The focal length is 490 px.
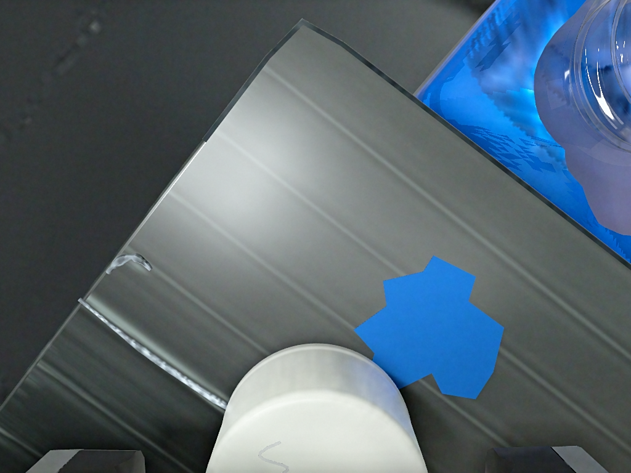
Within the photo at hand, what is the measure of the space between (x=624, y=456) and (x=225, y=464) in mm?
86

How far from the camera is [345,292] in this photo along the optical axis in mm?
104

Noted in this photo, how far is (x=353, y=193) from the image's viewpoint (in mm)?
103

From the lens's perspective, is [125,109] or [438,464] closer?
[438,464]

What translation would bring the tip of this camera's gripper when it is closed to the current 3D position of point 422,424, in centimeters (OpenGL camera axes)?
(2.3, 0.3, -2.0)

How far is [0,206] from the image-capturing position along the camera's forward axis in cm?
25.8

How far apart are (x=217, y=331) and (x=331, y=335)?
24 mm

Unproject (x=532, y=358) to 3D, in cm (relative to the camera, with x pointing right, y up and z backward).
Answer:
(4.6, -2.6, -10.5)

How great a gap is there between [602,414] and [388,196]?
0.216 feet

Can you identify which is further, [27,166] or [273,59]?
[27,166]

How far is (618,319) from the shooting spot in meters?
0.104

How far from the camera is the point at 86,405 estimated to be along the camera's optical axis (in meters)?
0.106

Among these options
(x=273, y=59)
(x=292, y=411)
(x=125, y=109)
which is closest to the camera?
(x=292, y=411)

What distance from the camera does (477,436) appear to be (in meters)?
0.106

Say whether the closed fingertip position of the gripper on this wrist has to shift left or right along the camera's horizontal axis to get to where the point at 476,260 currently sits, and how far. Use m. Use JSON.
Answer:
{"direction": "right", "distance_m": 0.034}

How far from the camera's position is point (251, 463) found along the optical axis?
81 mm

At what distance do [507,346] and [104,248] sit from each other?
0.218 meters

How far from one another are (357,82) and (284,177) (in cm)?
2.4

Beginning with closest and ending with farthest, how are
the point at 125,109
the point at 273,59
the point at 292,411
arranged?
the point at 292,411
the point at 273,59
the point at 125,109

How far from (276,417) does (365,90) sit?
2.57 inches

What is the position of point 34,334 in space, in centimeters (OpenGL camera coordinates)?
(-15.0, -5.2, -26.3)

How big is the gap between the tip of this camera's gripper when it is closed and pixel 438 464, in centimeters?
3.4

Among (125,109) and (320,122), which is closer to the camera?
(320,122)

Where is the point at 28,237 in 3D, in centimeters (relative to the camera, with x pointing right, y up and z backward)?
(-15.1, 0.0, -25.9)

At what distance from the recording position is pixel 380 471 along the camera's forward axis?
0.266 feet

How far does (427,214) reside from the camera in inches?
4.05
